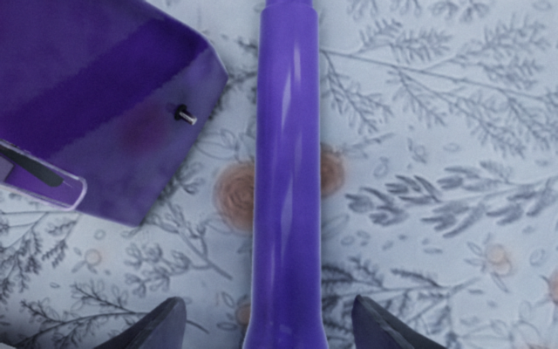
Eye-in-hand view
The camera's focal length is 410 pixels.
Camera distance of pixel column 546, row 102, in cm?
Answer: around 21.8 centimetres
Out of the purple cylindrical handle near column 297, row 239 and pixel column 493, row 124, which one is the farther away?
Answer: pixel column 493, row 124
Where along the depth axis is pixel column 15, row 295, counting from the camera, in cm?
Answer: around 23.7 centimetres
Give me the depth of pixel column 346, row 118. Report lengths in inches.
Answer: around 8.9 inches
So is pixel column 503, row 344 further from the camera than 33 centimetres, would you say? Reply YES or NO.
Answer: NO
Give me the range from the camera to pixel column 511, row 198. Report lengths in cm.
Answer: around 21.8 centimetres
